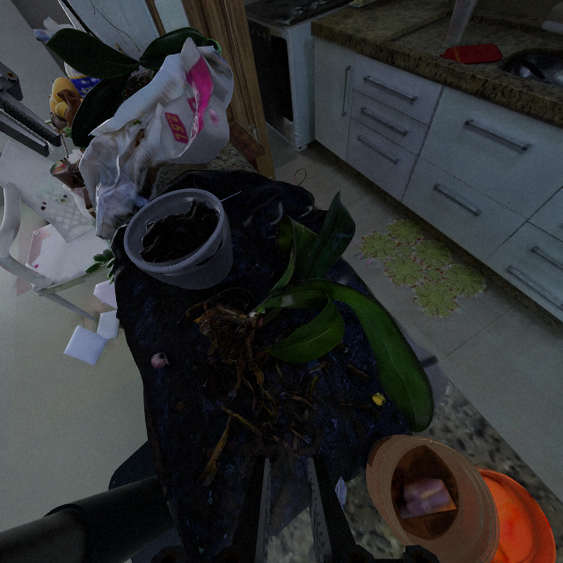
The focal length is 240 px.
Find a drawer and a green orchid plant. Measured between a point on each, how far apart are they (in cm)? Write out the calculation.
Drawer: pixel (522, 241), depth ≈ 113.9 cm
Green orchid plant: pixel (301, 245), depth ≈ 38.3 cm
Difference in the image plane ≈ 110.4 cm
Depth difference = 113.9 - 38.3 = 75.6 cm
Straight-line distance = √(difference in the image plane² + depth difference²) = √(110.4² + 75.6²) = 133.8 cm
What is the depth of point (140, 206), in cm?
49.7
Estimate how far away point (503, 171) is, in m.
1.072
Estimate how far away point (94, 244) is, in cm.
147.2
